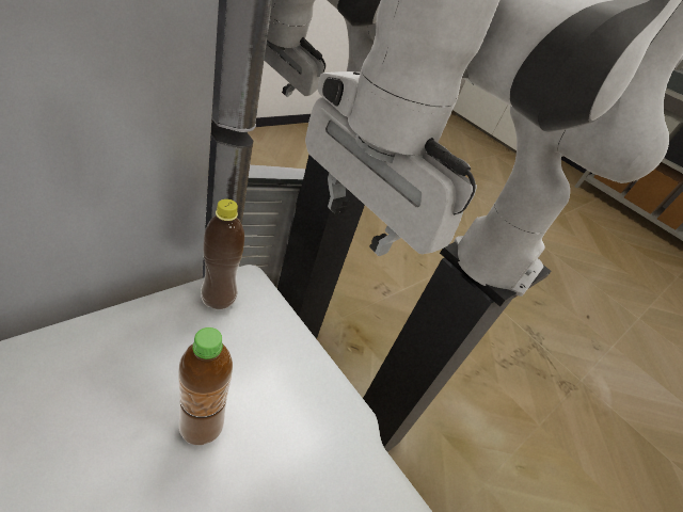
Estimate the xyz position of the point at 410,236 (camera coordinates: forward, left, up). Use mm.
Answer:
(388, -64, 18)

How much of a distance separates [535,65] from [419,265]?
1922 mm

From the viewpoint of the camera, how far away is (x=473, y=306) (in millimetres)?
874

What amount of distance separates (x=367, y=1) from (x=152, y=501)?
2.560 feet

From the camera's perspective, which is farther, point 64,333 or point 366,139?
point 64,333

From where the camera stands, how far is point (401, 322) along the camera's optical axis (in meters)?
1.870

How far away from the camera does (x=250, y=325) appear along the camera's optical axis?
2.470 feet

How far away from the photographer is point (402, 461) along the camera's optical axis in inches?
55.19

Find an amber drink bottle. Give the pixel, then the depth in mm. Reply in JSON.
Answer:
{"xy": [201, 415], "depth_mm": 519}

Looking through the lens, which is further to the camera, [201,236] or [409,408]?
[409,408]

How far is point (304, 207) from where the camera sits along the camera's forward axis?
1.254 meters

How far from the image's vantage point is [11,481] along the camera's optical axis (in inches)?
19.64

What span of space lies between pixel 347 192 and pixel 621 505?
58.97 inches

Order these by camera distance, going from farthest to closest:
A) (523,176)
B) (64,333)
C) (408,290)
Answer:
(408,290), (523,176), (64,333)

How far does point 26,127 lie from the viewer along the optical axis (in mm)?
480

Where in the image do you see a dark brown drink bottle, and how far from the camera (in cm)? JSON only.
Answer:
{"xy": [229, 245], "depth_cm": 65.4}

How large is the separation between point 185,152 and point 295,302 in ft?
2.926

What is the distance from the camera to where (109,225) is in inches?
24.92

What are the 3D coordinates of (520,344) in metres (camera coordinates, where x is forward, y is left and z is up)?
(1.966, -0.847, -0.417)
